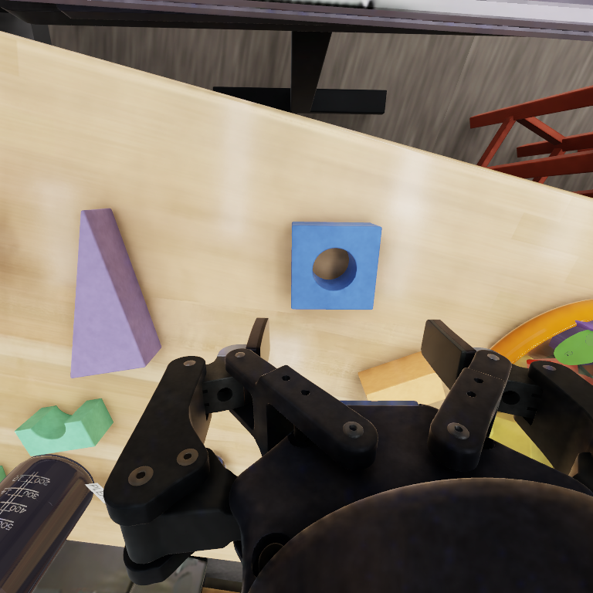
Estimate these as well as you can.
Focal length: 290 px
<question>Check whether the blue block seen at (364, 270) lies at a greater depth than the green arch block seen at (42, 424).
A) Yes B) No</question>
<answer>B)</answer>
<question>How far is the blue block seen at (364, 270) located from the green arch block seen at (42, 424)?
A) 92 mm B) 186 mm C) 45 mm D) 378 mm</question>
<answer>D)</answer>
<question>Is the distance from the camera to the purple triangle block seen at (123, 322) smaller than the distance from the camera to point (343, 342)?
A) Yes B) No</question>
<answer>A)</answer>
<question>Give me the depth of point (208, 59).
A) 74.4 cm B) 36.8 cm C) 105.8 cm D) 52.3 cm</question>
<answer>C)</answer>
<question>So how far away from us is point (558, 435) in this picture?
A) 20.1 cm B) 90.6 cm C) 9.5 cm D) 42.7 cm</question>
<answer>C)</answer>
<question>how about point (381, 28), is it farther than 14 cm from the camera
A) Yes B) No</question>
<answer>A)</answer>
